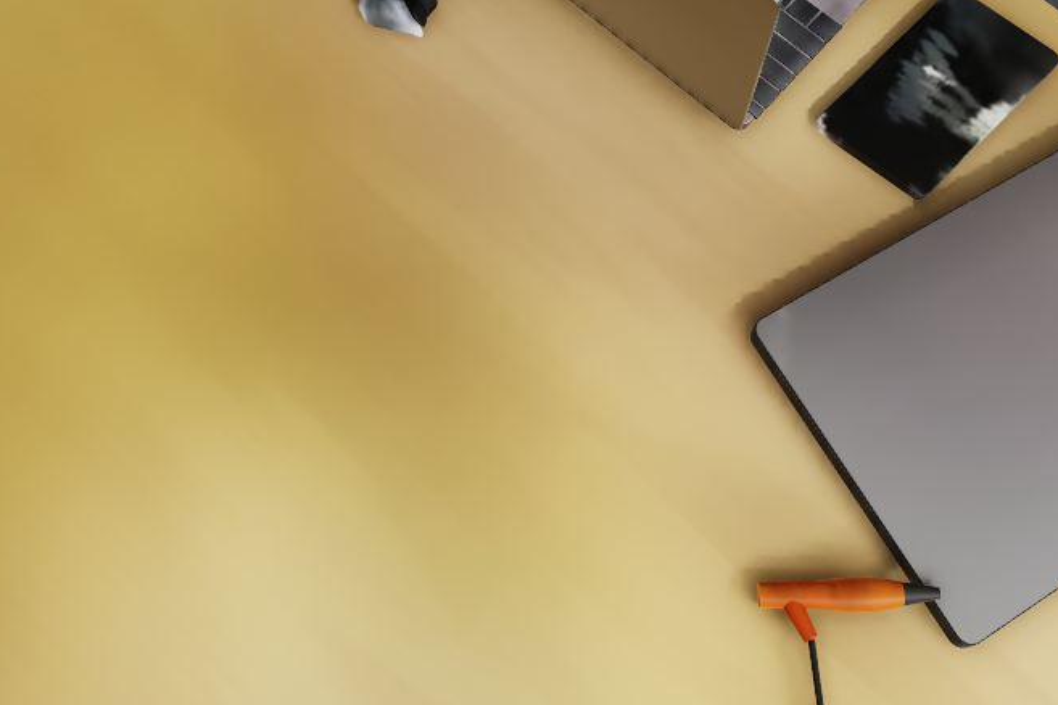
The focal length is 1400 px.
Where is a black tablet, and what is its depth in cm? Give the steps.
Pixel: (928, 123)
Endpoints: (892, 46), (983, 138)
Size in the image = √((983 − 892)² + (138 − 46)²) = 129 px
True size ≈ 9.5 cm
Depth = focal length × true size / size in the image = 1400 × 9.5 / 129 = 103.1 cm
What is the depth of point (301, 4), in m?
1.023
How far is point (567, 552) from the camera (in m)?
0.868
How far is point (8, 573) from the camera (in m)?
0.833
